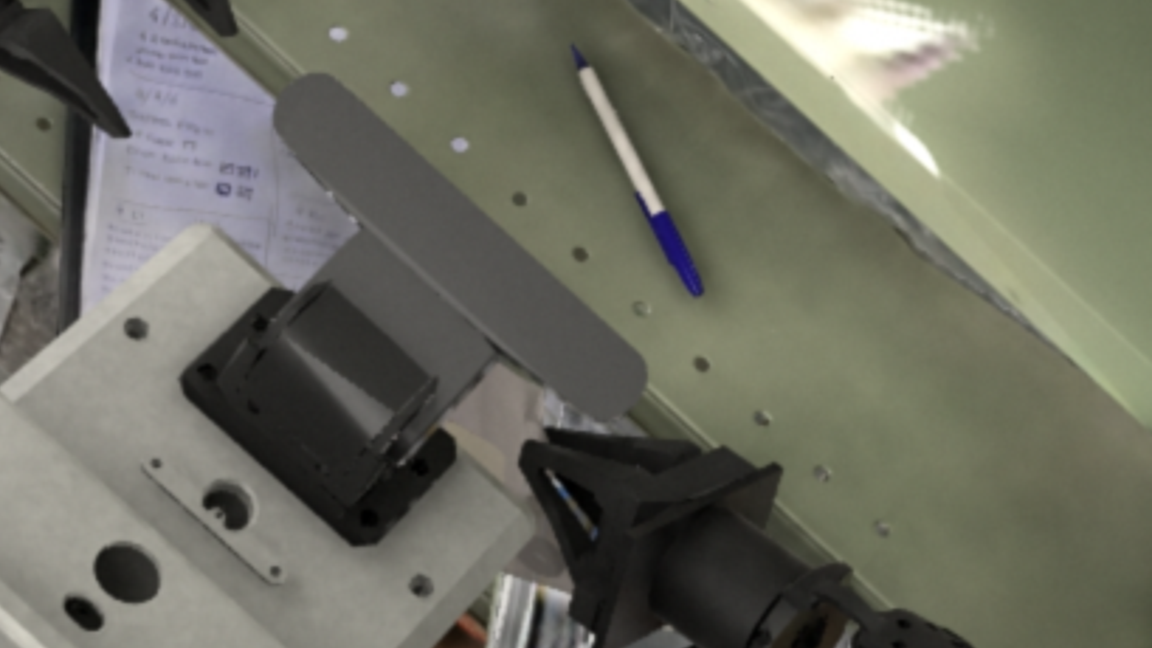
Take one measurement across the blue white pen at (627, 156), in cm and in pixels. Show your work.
Actual size ≈ 14.5 cm
Endpoints: (572, 51), (699, 295)
Size in pixels = √((699 − 572)² + (295 − 51)²) = 275 px
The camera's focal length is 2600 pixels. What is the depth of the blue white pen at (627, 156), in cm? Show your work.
Distance = focal length × actual size / size in pixels = 2600 × 14.5 / 275 = 137.1 cm
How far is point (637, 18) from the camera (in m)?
1.354
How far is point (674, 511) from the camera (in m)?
1.110
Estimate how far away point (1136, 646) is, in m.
1.303
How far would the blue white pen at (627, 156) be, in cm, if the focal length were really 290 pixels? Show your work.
Distance = focal length × actual size / size in pixels = 290 × 14.5 / 275 = 15.3 cm
